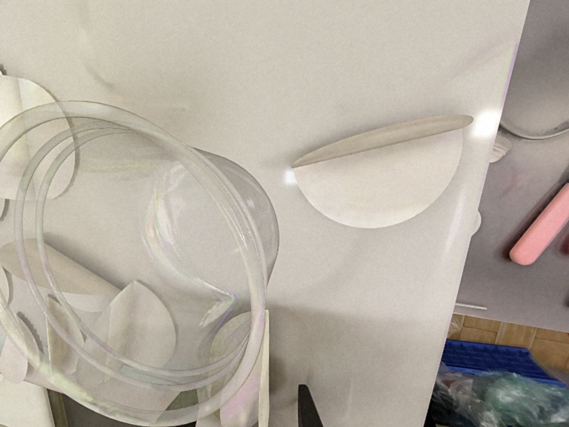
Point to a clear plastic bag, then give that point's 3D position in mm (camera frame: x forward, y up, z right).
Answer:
(483, 409), at (888, -764, 775)

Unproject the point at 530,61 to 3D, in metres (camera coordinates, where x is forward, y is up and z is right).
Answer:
(0.263, 0.175, 0.284)

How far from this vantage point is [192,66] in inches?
3.16

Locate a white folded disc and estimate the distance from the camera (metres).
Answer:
[401, 172], 0.072 metres

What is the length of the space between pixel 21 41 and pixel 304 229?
0.137 m

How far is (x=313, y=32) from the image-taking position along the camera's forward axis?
70 mm

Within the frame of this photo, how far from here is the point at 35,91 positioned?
93 millimetres

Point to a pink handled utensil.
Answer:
(553, 224)

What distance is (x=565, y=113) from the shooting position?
10.47 inches

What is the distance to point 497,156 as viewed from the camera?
0.927ft

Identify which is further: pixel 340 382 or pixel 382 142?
pixel 340 382

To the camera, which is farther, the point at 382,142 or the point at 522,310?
the point at 522,310

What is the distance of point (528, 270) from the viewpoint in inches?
12.13

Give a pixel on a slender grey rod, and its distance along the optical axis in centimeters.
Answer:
(565, 128), 26.0 centimeters

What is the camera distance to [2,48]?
9.5 centimetres

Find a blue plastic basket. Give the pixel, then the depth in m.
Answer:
[510, 357], 1.051 m

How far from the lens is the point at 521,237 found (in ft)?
0.974

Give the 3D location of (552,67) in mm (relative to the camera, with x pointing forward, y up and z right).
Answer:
(260, 167, 305)

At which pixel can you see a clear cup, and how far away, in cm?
(130, 234), 9.5 cm

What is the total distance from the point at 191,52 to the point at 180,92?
0.045ft

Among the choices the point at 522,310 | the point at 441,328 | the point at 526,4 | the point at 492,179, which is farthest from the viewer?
the point at 522,310

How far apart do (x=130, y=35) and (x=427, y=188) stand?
116 mm

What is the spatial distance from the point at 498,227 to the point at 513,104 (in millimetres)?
153
